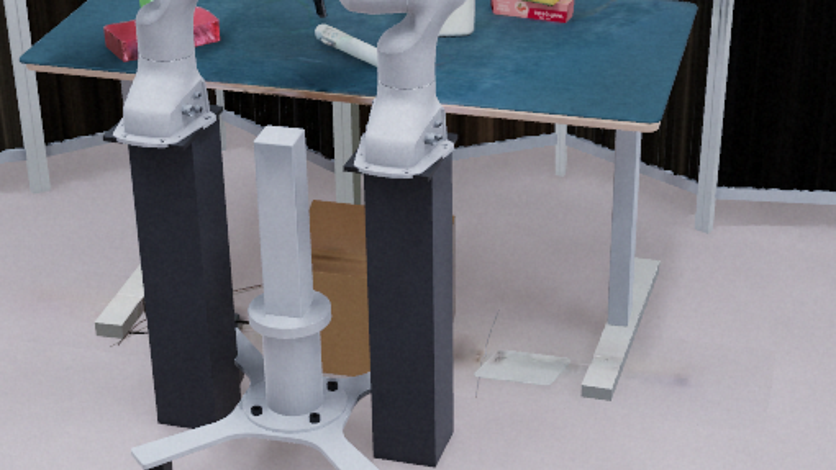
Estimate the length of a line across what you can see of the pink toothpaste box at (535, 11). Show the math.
Actual size: about 19.3 cm
Edges: (491, 11), (573, 11)
Size in pixels = 573 - 491 = 82 px
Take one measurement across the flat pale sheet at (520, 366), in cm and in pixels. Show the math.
Actual size: about 17.8 cm
Edges: (485, 362), (560, 372)
Size in pixels = sqrt((560 - 485)^2 + (372 - 362)^2) = 76 px
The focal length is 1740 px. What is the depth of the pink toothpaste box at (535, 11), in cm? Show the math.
Depth = focal length * actual size / size in pixels = 1740 * 19.3 / 82 = 409.5 cm
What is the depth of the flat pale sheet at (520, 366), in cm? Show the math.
Depth = focal length * actual size / size in pixels = 1740 * 17.8 / 76 = 407.5 cm
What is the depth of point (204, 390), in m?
3.782
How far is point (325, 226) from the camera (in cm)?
410.8
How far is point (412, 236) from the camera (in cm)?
346.3
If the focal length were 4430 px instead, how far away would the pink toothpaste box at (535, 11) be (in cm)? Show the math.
Depth = focal length * actual size / size in pixels = 4430 * 19.3 / 82 = 1042.7 cm
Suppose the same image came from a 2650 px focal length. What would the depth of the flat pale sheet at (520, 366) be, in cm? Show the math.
Depth = focal length * actual size / size in pixels = 2650 * 17.8 / 76 = 620.7 cm
